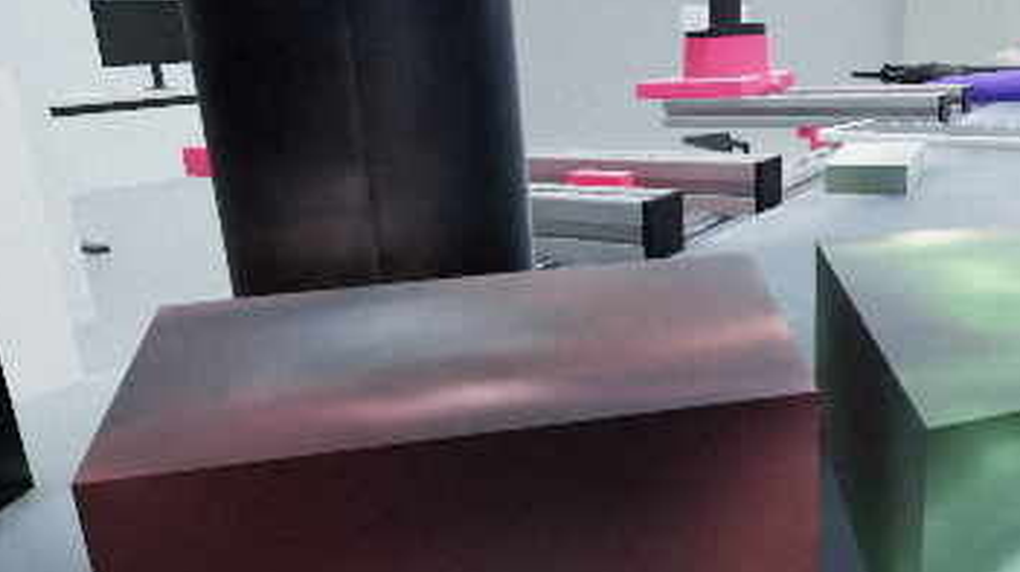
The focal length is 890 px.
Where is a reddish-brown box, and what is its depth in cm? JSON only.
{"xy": [454, 466], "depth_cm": 11.0}
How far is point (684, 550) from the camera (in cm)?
12.0
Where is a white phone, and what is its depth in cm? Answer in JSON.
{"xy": [1018, 135], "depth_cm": 62.4}
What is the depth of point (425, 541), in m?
0.112
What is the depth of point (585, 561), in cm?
11.7
